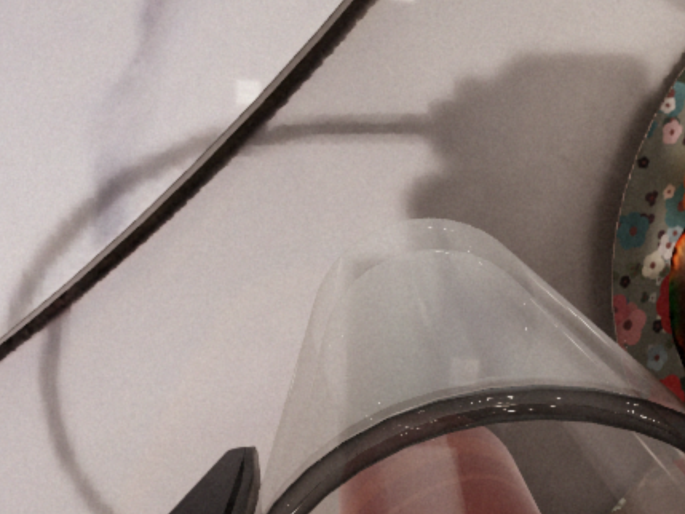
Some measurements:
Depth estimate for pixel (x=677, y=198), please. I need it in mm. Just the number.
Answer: 226
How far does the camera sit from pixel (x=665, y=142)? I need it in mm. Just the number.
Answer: 215
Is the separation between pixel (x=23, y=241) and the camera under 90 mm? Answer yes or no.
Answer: No
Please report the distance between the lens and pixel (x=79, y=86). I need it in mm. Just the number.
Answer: 203
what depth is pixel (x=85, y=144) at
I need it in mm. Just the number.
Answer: 206
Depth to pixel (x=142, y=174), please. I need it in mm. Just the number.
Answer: 207
